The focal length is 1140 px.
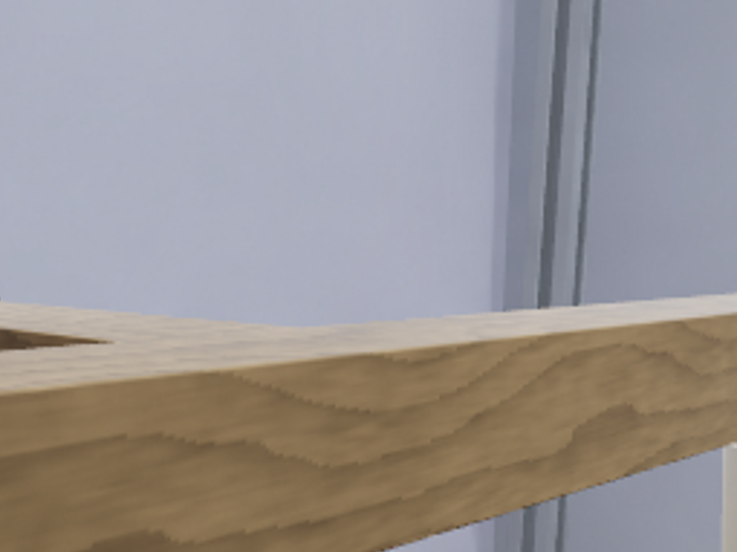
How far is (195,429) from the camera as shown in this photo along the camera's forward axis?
0.236 ft

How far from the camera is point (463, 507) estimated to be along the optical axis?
97 mm

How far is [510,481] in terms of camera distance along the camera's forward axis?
10.3 centimetres

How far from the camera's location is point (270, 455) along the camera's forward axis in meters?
0.078

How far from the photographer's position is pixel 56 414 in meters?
0.063

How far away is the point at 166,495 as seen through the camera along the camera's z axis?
70mm

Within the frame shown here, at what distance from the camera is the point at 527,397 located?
0.342 ft

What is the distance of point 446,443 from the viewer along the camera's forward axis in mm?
95

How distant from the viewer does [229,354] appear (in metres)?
0.082
